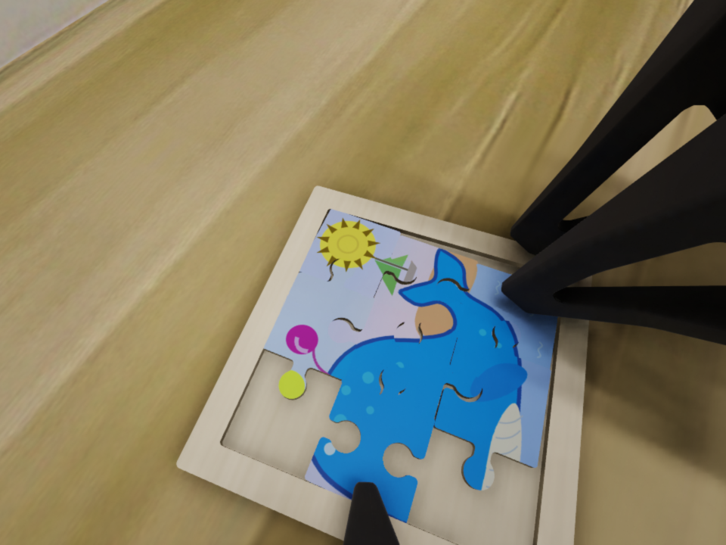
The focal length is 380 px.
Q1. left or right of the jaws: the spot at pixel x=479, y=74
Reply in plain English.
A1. To line up with the spot at pixel x=479, y=74, the gripper must shift right.

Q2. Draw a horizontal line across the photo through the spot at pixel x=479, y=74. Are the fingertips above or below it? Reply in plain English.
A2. In the photo, the fingertips are below the spot at pixel x=479, y=74.

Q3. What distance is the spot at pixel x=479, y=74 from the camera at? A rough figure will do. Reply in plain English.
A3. The camera is separated from the spot at pixel x=479, y=74 by 0.20 meters.

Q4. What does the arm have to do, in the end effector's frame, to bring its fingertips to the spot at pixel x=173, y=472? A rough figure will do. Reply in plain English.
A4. Measured from the fingertips in the end effector's frame, the spot at pixel x=173, y=472 lies 0.06 meters to the left, 0.01 meters down and 0.01 meters forward.

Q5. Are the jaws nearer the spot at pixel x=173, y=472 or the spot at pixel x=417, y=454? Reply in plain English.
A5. Of the spot at pixel x=173, y=472 and the spot at pixel x=417, y=454, the manipulator's fingertips sit nearer to the spot at pixel x=417, y=454.

